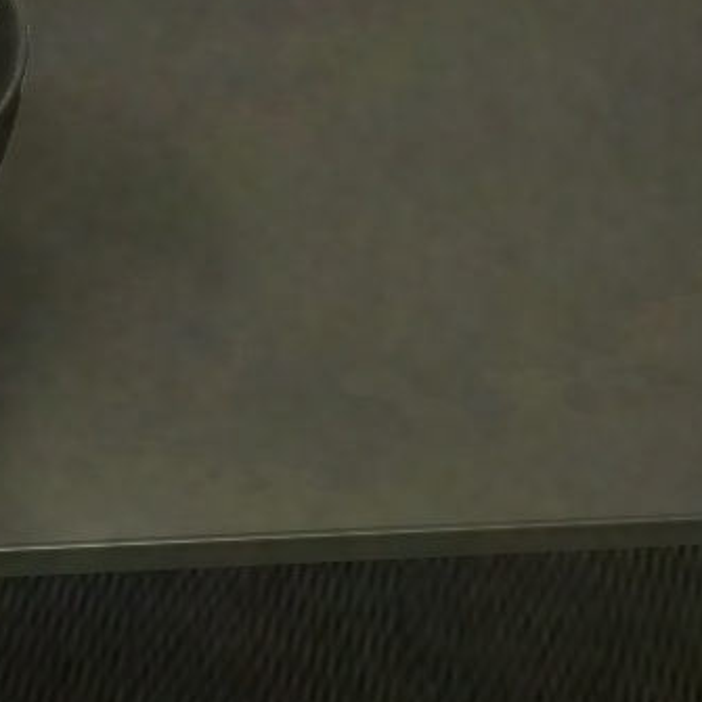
Please tell me the depth of pixel (527, 45) as seen from the camera. Report lengths in centimeters. Digits only. 121.6
Who is nearer to the camera, pixel (524, 321) or pixel (453, 573)? pixel (524, 321)
Depth check: which is nearer the camera, pixel (520, 212) or pixel (51, 598)? pixel (520, 212)
What depth would a depth sensor at the camera report for pixel (692, 179) in centimeters? Digits only. 115.5
Let me know the depth of pixel (133, 474). Report lengths in centimeters. Digits only. 104.2
Could you work out the distance between pixel (453, 573) and pixel (692, 179) in centimeters? Digits only. 101.0
